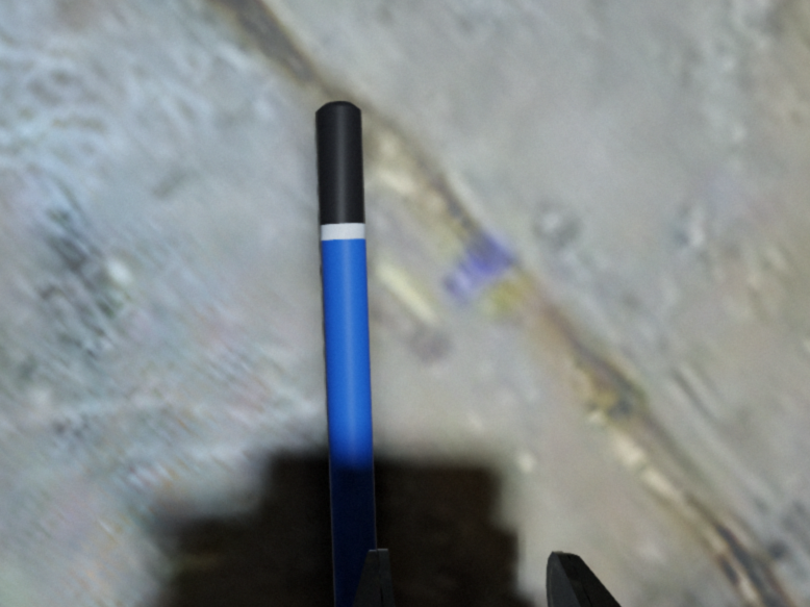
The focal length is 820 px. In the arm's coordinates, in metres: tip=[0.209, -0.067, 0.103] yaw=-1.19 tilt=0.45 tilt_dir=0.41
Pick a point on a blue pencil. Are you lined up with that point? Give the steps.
Blue pencil: at (348, 253)
Going straight down, the gripper lands at: (425, 463)
Error right in the picture: about -0.013 m
Error up in the picture: about 0.037 m
Picture right, in the arm's axes = (cos(yaw), sin(yaw)) = (cos(-1.19), sin(-1.19)) = (0.372, -0.928)
Picture up, in the arm's axes = (-sin(yaw), cos(yaw)) = (0.928, 0.372)
Move = error right * picture right + error up * picture up = -0.013 * (0.372, -0.928) + 0.037 * (0.928, 0.372) = (0.029, 0.026) m
Goal = tip + move = (0.209, -0.067) + (0.029, 0.026) = (0.238, -0.041) m
Length of the move = sqrt(0.029^2 + 0.026^2) = 0.039 m
Lined up (within 0.02 m)? 0.039 >= 0.02, so no
